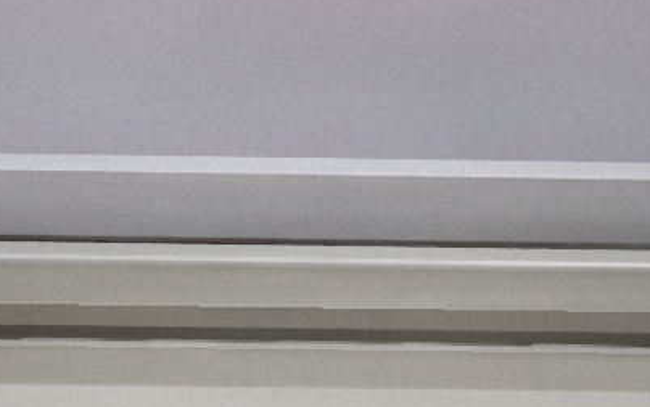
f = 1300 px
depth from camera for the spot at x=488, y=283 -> around 0.274 m
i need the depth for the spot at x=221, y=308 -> around 0.283 m
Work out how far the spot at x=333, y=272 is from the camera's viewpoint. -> around 0.273 m
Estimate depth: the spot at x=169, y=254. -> around 0.272 m
